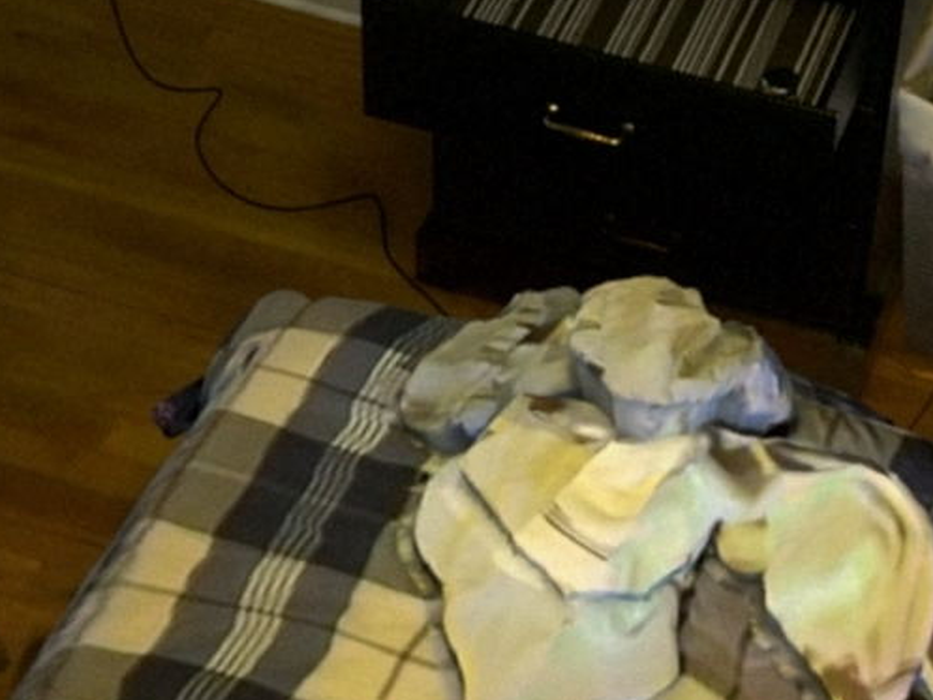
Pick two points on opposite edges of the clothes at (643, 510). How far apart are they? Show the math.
Actual size: about 51.7 cm
Edge pixels: (419, 509), (927, 513)
Apparent size = sqrt((927 - 419)^2 + (513 - 509)^2) = 508 px
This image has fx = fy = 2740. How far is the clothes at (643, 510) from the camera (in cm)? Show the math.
Depth = focal length * actual size / apparent size = 2740 * 51.7 / 508 = 278.9 cm
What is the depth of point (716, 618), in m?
2.742
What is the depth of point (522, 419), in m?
2.814
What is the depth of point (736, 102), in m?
3.189
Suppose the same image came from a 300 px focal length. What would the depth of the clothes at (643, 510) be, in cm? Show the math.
Depth = focal length * actual size / apparent size = 300 * 51.7 / 508 = 30.5 cm
